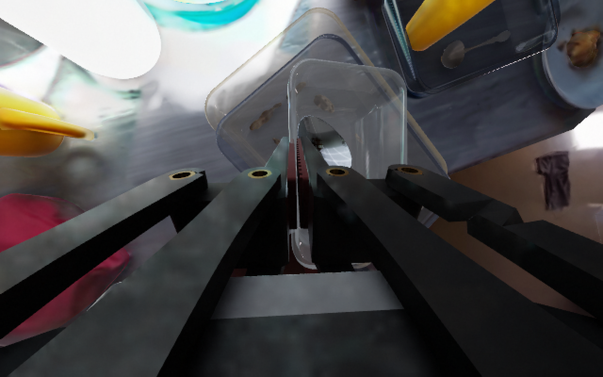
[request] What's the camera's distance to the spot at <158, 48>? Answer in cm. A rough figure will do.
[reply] 23 cm.
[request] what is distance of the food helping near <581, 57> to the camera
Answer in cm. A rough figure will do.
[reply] 35 cm.
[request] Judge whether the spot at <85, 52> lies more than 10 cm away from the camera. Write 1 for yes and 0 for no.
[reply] 1
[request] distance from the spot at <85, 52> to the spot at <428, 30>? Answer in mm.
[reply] 425 mm.
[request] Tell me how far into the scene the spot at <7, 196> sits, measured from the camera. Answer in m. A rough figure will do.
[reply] 0.21 m.
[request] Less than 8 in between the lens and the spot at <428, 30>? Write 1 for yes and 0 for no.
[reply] 0
